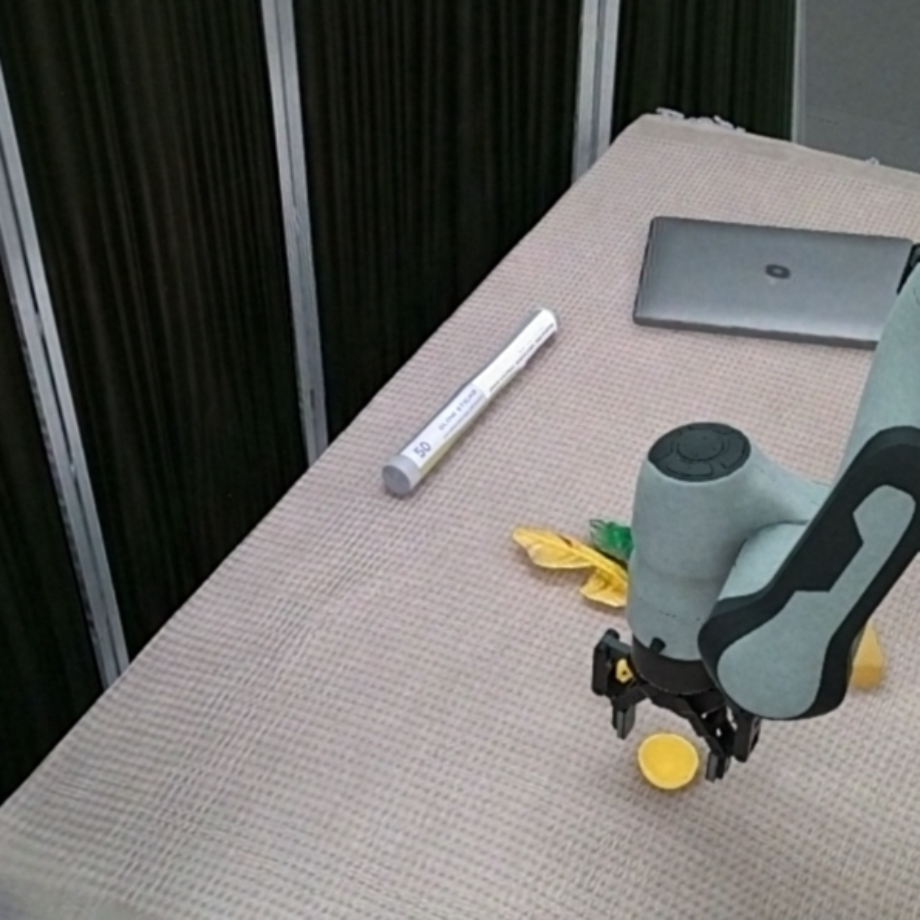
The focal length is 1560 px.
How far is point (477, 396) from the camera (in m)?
1.68
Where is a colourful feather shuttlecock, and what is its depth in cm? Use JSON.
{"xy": [560, 546], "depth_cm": 151.1}
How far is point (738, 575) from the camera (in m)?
1.06
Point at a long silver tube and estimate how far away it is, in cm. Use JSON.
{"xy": [455, 421], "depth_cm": 165.3}
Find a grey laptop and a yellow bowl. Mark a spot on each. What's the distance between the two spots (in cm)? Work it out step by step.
Grey laptop: at (695, 271), depth ≈ 186.0 cm
Yellow bowl: at (656, 759), depth ≈ 133.0 cm
Gap across the image ≈ 46.4 cm
Depth gap = 186.0 - 133.0 = 53.0 cm
Straight-line distance = √(gap across the image² + depth gap²) = √(46.4² + 53.0²) = 70.4 cm
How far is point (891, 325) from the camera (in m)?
0.94
